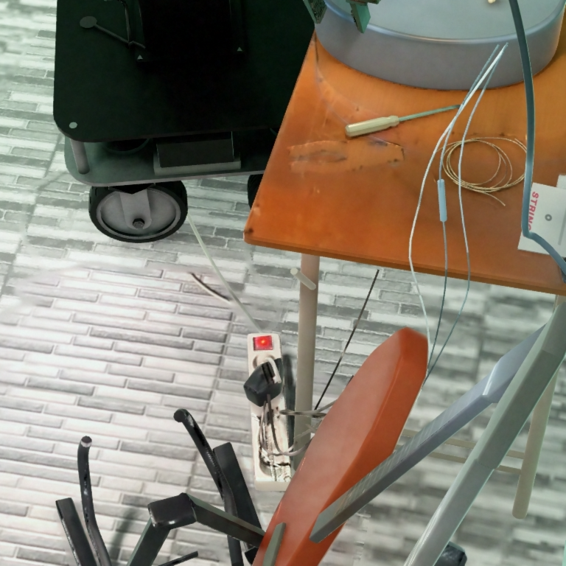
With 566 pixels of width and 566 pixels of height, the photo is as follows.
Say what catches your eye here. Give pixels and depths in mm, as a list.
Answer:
- screwdriver [365, 129]: 1628 mm
- black guitar stand [154, 535]: 1651 mm

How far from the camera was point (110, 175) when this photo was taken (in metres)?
2.111

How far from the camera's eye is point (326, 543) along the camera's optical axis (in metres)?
1.689

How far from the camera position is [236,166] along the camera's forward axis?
210.3cm

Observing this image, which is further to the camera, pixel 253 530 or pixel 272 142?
pixel 272 142

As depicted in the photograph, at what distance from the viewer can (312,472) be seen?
179.7 cm

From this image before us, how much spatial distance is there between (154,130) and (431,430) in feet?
2.820

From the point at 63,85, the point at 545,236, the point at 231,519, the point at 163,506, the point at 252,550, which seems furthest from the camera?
the point at 63,85

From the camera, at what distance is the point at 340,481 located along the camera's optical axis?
1634 millimetres

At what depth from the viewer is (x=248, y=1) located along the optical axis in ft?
7.163

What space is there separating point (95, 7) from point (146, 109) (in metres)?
0.254

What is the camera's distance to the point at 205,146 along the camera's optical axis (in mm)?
2059

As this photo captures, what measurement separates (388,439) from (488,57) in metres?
0.486

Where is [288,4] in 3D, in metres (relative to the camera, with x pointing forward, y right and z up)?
(2.177, 0.009, 0.461)

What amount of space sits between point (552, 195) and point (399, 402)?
12.09 inches

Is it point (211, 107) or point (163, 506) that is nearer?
point (163, 506)

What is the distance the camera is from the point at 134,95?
6.781 feet

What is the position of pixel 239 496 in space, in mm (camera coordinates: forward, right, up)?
(2047, -68, -332)
